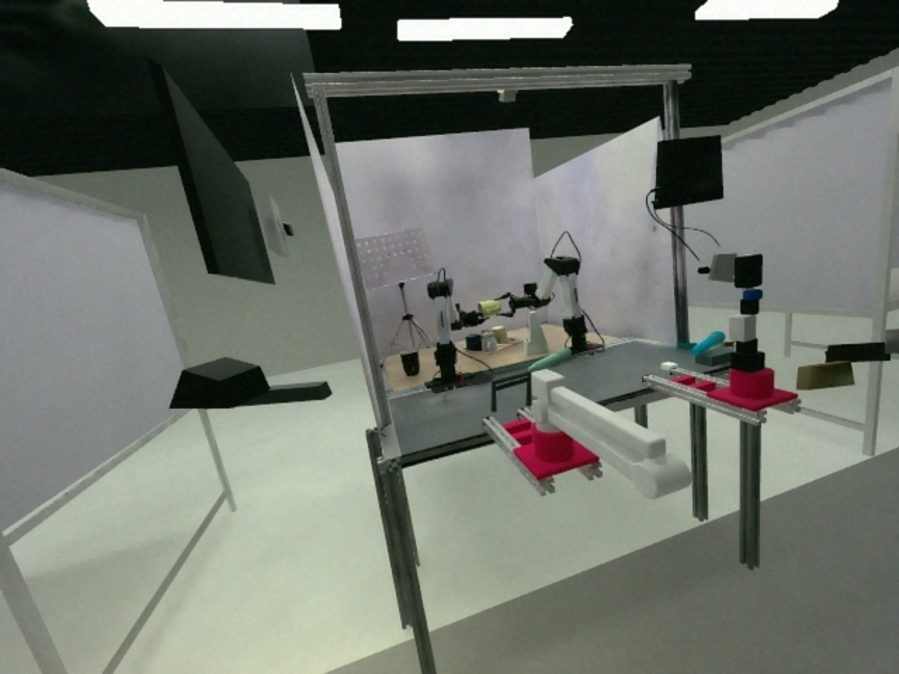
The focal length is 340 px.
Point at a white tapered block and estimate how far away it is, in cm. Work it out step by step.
Pixel: (541, 347)
Edges: (536, 316), (536, 355)
Apparent span = 355 - 316 = 39 px
True span ≈ 18.0 cm
Depth = focal length · true span / apparent span = 340 · 18.0 / 39 = 156.9 cm
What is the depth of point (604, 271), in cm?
169.9
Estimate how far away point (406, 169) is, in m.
1.96
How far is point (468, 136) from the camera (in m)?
2.02
